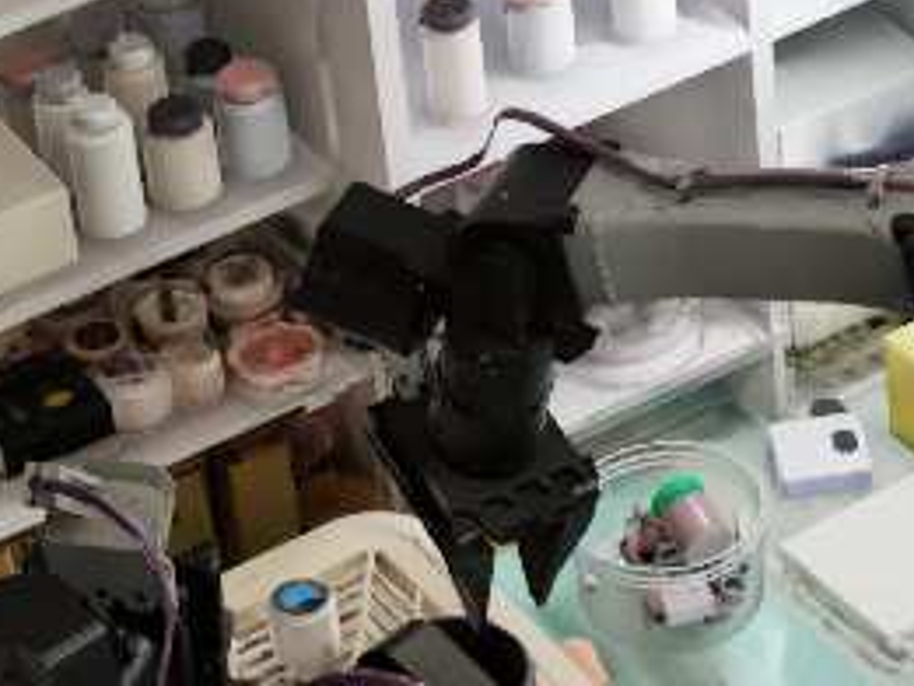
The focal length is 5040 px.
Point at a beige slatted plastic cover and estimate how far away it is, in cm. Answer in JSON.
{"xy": [407, 533], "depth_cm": 273.8}
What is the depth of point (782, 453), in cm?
286.6
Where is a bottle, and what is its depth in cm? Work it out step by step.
Position in the image: (190, 169)
Endpoints: (170, 94), (189, 209)
Span in the image = sqrt((189 - 170)^2 + (209 - 94)^2) = 117 px
Physical span ≈ 6.2 cm
Distance = focal length * physical span / span in the image = 5040 * 6.2 / 117 = 267.1 cm
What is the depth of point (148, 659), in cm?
242.4
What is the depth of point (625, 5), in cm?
273.2
